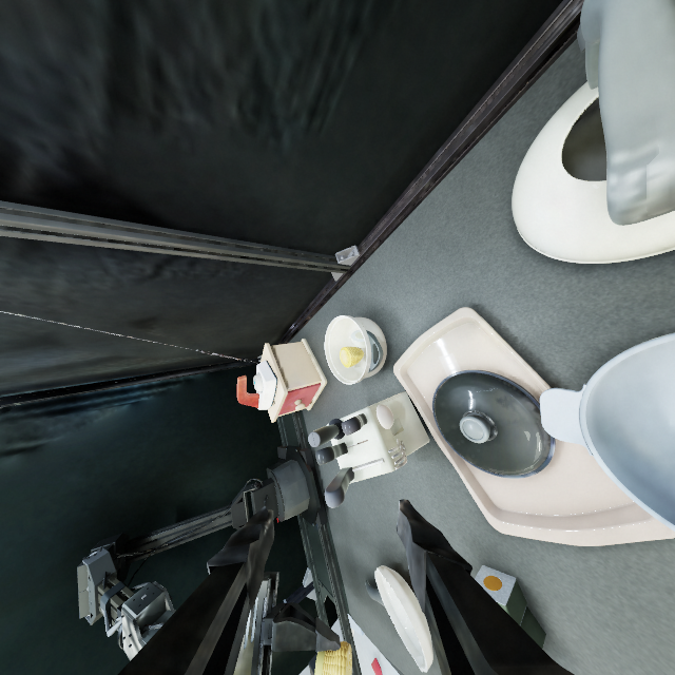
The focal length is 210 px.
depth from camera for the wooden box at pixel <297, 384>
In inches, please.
18.8 inches
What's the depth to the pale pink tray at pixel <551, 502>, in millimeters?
198 millimeters
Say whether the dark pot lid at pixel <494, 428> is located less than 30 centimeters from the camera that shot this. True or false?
true
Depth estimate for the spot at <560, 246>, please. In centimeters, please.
15.3 centimeters
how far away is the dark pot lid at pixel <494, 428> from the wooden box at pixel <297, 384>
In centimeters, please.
36.5 centimeters
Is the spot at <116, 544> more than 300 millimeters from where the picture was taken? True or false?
true
